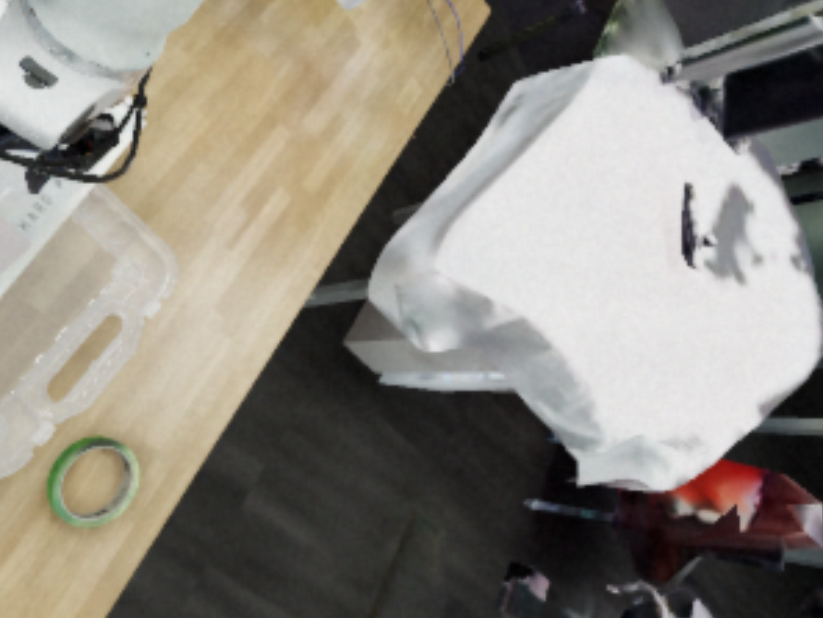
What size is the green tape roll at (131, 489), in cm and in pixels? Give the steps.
Real size ≈ 10.1 cm
Edges: (62, 451), (121, 511)
Apparent size = sqrt((121 - 62)^2 + (511 - 451)^2) = 84 px
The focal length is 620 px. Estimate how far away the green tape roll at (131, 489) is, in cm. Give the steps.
Distance from the camera = focal length * real size / apparent size = 620 * 10.1 / 84 = 74.5 cm
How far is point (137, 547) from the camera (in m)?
0.786
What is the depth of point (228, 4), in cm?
98.9
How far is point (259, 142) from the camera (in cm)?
98.9
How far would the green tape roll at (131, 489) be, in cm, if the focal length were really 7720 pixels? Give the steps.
Distance from the camera = focal length * real size / apparent size = 7720 * 10.1 / 84 = 928.2 cm
